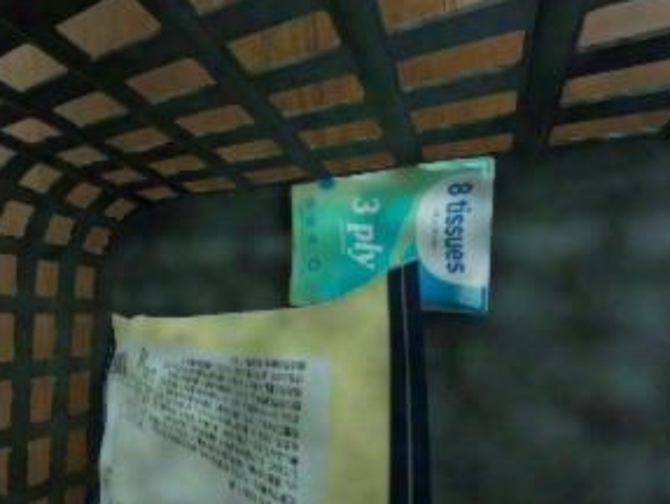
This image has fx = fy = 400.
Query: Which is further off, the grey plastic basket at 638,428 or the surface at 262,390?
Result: grey plastic basket at 638,428
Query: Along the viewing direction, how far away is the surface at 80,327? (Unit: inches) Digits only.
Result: 10.9
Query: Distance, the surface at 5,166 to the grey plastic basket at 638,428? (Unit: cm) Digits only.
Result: 25.9
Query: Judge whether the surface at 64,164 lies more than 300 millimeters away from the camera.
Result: No.
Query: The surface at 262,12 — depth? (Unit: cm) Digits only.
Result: 9.5
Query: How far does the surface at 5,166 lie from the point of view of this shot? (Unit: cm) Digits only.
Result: 15.2
